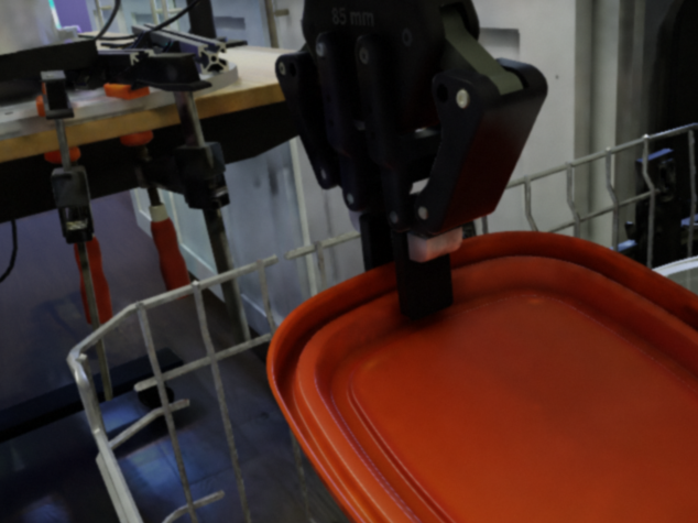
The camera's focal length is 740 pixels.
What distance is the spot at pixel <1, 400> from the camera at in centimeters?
Approximately 171.3cm.
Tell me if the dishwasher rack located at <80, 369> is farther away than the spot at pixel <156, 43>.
No.
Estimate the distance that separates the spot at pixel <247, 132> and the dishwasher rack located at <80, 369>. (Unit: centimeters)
Approximately 37.0cm.
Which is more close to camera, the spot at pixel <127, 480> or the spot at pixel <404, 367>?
The spot at pixel <404, 367>.
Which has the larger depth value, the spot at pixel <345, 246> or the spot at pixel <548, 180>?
The spot at pixel <345, 246>.
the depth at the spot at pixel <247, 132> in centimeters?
Approximately 67.3cm.
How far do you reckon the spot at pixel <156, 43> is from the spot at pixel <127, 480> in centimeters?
Approximately 87.1cm.
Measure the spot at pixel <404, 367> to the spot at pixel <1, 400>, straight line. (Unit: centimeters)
Approximately 168.7cm.
